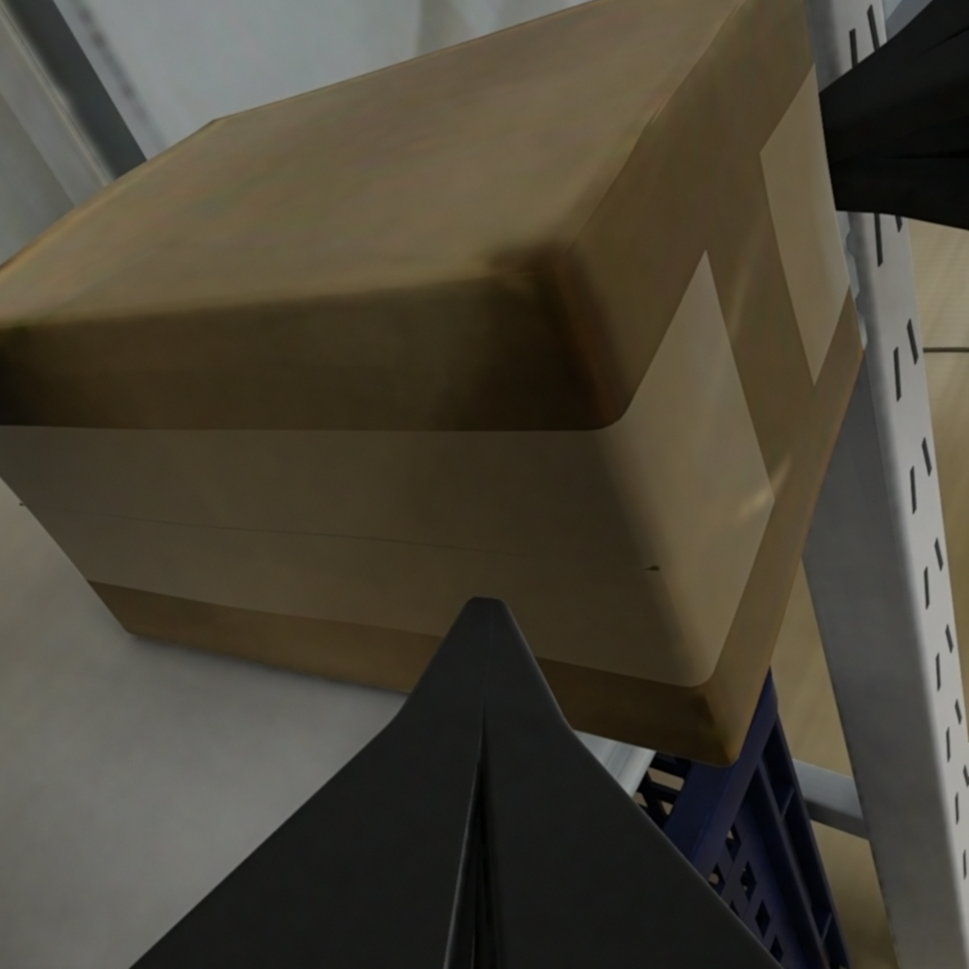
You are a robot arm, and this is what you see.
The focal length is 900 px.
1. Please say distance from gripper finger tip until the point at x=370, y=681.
about 58 millimetres
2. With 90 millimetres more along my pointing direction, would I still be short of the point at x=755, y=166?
no
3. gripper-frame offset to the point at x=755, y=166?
right by 38 millimetres / up by 47 millimetres / forward by 53 millimetres
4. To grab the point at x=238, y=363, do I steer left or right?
left
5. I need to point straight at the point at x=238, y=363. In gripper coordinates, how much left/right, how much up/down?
left by 34 millimetres / up by 29 millimetres
